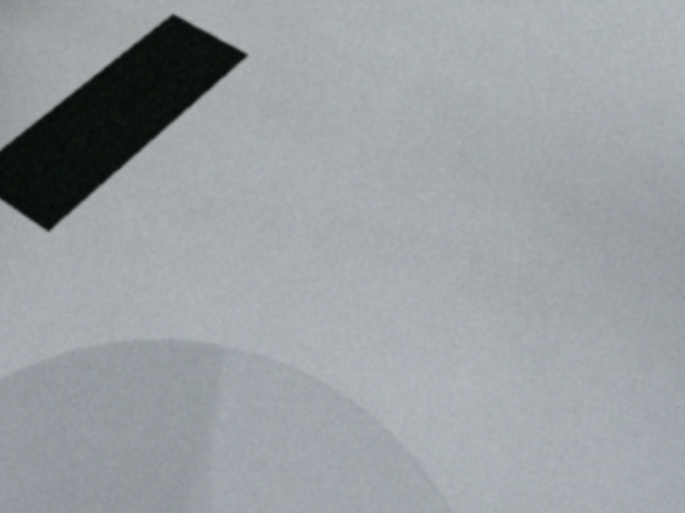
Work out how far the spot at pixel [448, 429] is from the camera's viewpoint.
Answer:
Approx. 0.267m.
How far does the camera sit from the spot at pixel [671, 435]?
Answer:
Approx. 0.275m.
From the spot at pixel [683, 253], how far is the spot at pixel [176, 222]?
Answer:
Approx. 0.133m.
